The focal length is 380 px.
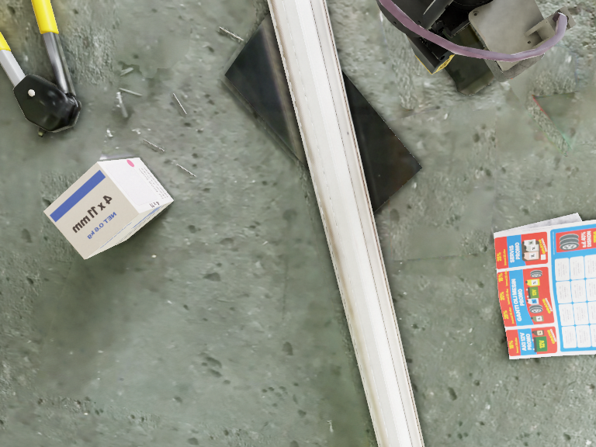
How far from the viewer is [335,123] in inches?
21.40

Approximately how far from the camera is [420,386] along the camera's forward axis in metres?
0.647

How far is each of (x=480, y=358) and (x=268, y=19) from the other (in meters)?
0.619

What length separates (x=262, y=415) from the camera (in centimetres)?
69.7

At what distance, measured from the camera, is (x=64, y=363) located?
28.51 inches

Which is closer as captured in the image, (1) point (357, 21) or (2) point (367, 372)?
(1) point (357, 21)

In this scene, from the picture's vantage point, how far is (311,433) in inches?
27.29

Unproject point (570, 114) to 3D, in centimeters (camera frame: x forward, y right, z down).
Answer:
(52.9, 37.7, -15.1)

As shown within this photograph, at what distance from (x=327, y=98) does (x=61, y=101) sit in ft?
1.340

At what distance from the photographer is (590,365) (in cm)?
60.4

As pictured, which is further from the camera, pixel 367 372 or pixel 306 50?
pixel 367 372

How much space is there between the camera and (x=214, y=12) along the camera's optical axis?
55.4 centimetres

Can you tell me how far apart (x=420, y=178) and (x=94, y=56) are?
53.3 centimetres

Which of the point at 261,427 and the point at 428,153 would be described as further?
the point at 261,427

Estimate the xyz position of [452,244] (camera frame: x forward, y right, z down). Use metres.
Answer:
(0.588, 0.239, 0.033)

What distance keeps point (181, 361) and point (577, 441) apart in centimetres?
68.9

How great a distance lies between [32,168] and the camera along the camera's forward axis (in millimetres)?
643
